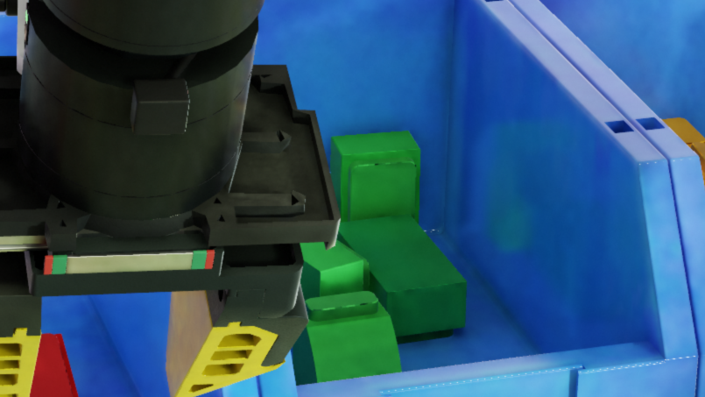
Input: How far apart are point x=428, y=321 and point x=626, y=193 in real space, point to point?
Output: 130 millimetres
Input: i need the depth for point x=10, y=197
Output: 748 millimetres
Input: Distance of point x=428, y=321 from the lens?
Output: 1112 millimetres
